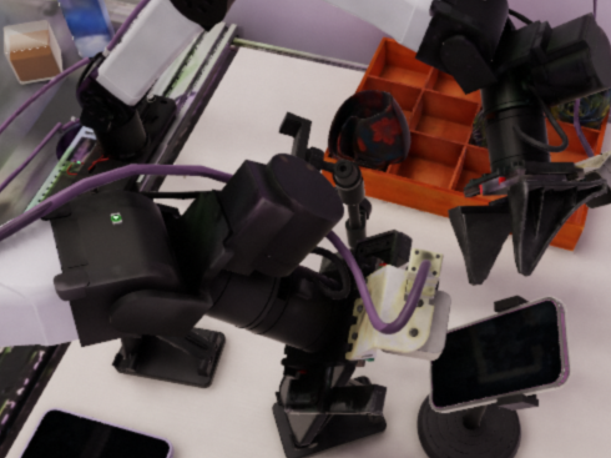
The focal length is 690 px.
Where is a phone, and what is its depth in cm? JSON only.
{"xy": [536, 343], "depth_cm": 56.2}
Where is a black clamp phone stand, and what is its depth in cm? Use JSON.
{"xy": [351, 175], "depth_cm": 62.8}
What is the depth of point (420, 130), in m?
1.00
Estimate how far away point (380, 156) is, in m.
0.90
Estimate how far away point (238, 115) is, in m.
1.02
